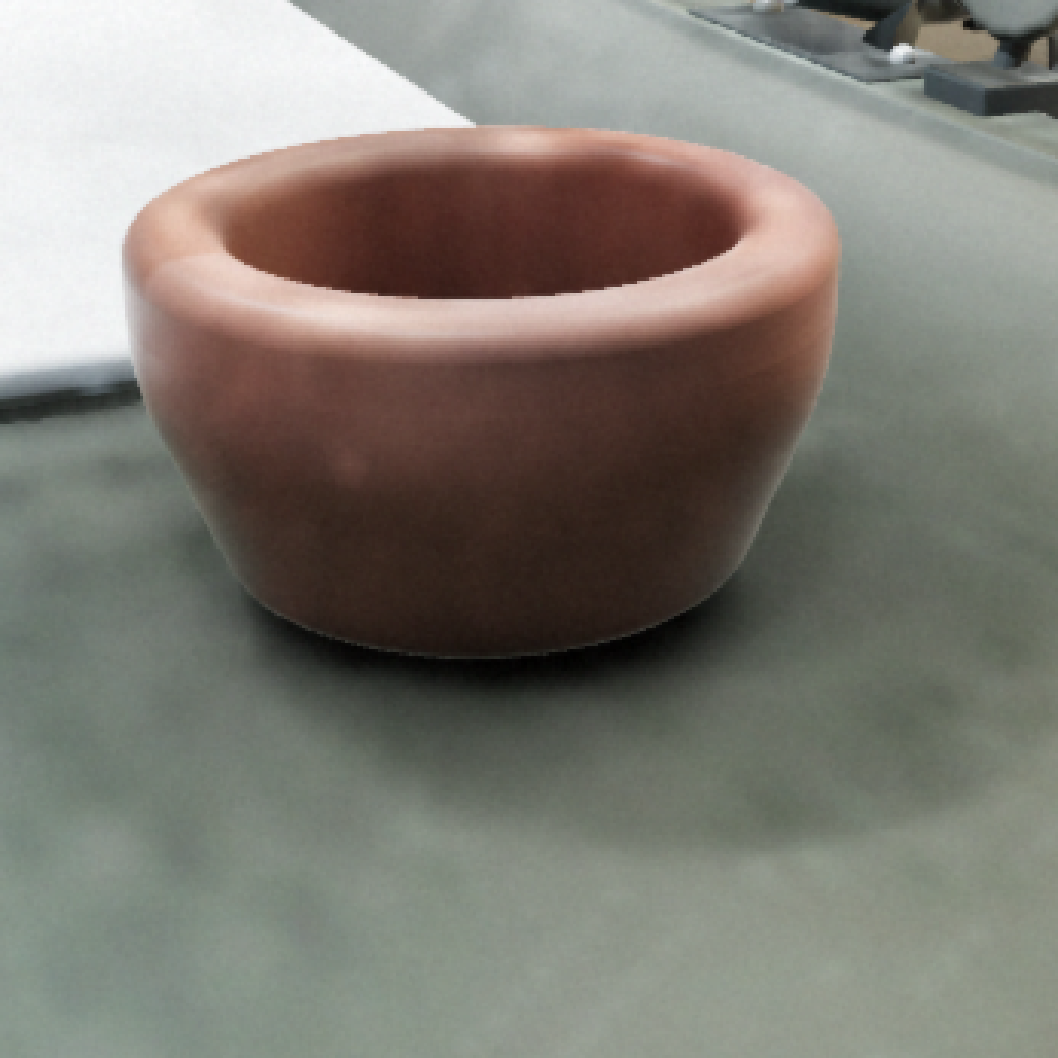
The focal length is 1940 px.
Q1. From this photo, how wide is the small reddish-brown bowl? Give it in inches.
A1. about 2.4 inches

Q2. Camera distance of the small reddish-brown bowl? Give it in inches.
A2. about 6.3 inches

